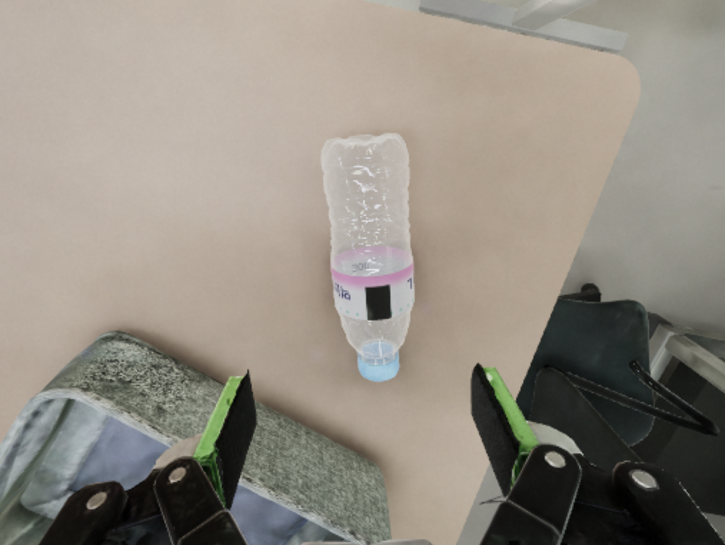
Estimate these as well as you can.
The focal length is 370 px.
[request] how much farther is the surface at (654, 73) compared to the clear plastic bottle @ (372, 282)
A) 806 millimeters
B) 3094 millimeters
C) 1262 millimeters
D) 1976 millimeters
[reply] A
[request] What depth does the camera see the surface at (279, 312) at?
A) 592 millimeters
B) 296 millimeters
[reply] B
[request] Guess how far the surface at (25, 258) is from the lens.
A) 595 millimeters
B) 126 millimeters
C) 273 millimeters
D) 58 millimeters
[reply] C
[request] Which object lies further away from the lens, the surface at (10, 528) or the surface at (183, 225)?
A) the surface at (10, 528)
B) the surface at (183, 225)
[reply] A
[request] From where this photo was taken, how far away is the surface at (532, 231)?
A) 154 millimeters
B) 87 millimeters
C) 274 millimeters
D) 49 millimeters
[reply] C
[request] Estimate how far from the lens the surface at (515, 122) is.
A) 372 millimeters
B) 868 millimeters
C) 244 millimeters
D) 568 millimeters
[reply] C
